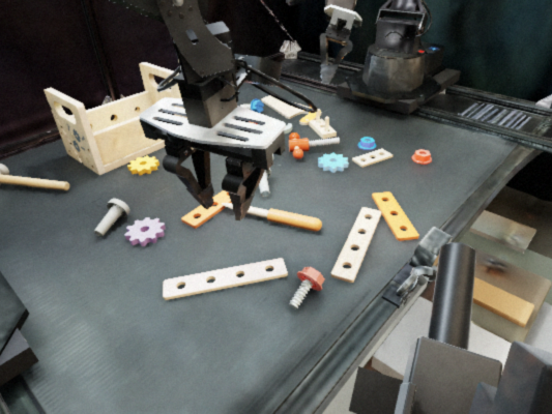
(1) Estimate depth: the orange handled screwdriver at column 300, row 220.
Solution: 555 millimeters.
(2) Compare the orange strip at column 388, row 206 with the red bolt at column 316, row 281: which one is closer to the camera?
Solution: The red bolt.
(3) whats closer to the camera the long cream strip at column 202, row 286 or the long pale strip at column 368, row 224
Solution: The long cream strip.
(4) If I'm looking through this camera, how far away is the tan rectangular block at column 506, row 300?
Solution: 676 millimeters.
(5) closer one? pixel column 316, row 33 / pixel column 543, row 175
Solution: Pixel column 543, row 175.
(6) Note to self: check how much farther pixel column 440, row 89 is from the camera than pixel column 313, row 235.
Solution: 339 millimeters.
